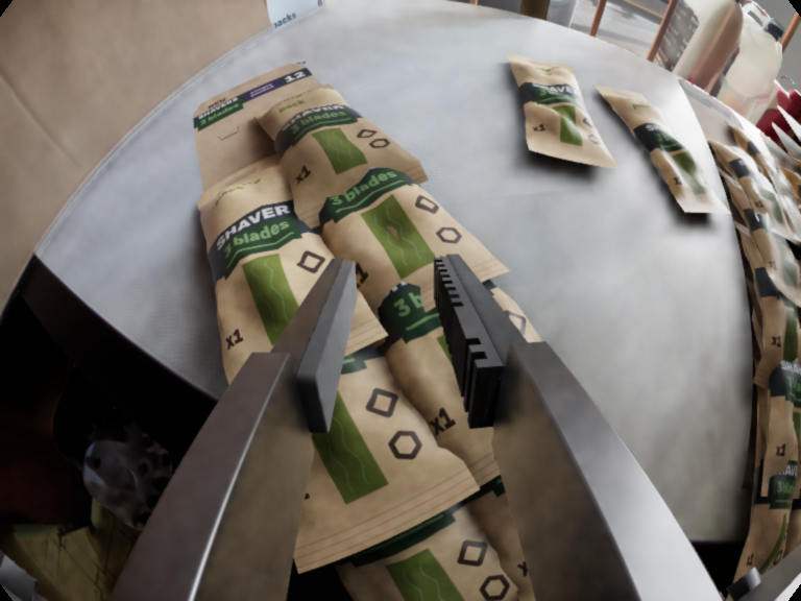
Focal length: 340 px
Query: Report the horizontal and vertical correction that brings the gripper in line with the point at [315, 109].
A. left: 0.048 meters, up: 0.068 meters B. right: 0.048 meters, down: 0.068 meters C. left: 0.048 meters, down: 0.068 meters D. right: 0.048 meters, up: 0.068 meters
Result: A
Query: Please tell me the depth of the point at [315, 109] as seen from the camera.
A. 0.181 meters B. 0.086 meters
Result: A
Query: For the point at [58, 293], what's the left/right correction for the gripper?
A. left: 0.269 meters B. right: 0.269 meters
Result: A
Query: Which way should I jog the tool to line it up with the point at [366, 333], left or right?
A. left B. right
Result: A
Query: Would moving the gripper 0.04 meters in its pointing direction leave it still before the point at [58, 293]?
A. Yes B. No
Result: A
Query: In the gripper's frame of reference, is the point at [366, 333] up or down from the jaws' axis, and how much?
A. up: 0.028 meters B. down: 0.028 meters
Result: B
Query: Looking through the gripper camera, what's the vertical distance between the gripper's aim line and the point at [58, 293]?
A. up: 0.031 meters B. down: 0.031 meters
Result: B
